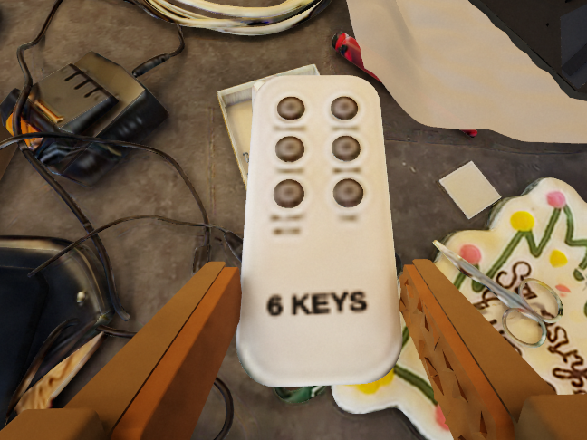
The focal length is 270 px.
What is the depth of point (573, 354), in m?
0.167
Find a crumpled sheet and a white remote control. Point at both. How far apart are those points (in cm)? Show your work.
Crumpled sheet: at (389, 14), depth ≈ 18.2 cm
White remote control: at (308, 193), depth ≈ 7.0 cm
Difference across the image ≈ 13.6 cm
Depth difference = 18.2 - 7.0 = 11.2 cm
Total distance = √(difference across the image² + depth difference²) = √(13.6² + 11.2²) = 17.6 cm
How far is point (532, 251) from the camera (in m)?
0.183
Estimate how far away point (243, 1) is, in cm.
25.9
